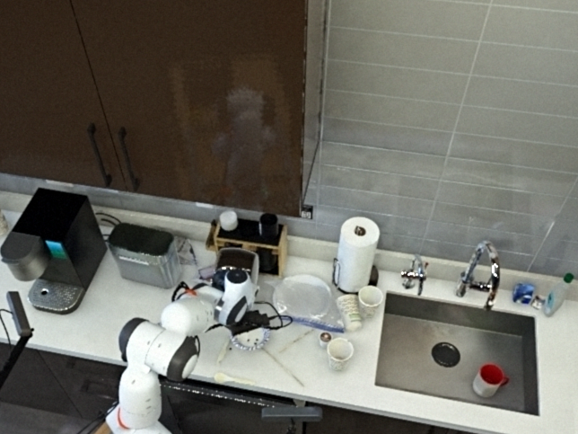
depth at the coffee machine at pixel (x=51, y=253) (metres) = 2.21
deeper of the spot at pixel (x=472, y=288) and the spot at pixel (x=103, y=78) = spot at pixel (x=472, y=288)
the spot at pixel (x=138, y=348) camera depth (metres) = 1.54
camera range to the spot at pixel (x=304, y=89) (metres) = 1.51
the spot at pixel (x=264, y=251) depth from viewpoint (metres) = 2.34
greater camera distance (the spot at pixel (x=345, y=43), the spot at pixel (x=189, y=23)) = spot at pixel (x=345, y=43)
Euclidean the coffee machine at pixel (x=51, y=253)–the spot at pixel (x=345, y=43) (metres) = 1.28
